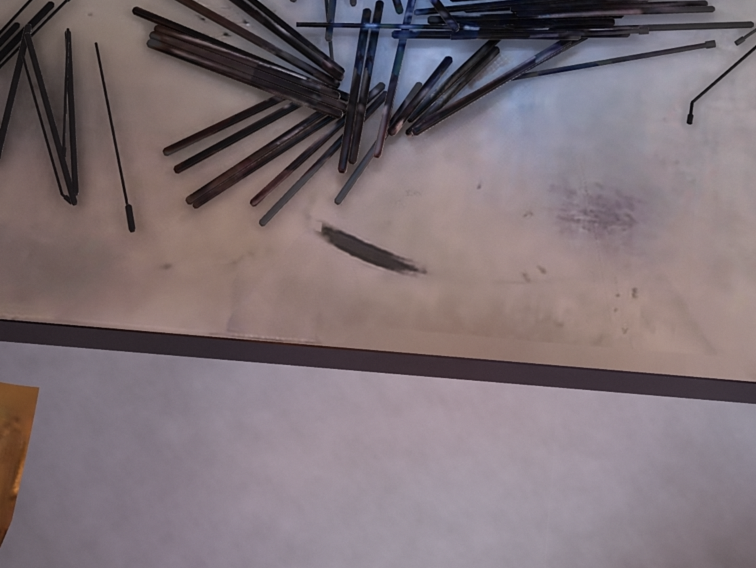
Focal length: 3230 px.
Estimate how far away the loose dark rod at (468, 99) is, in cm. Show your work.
Physical span ≈ 9.6 cm
Opposite edges: (412, 133), (568, 40)
Span in the image = sqrt((568 - 412)^2 + (133 - 40)^2) = 182 px
Distance = focal length * physical span / span in the image = 3230 * 9.6 / 182 = 170.4 cm
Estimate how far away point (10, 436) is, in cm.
162.4
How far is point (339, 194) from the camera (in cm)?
159.4
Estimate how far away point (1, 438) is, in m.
1.622
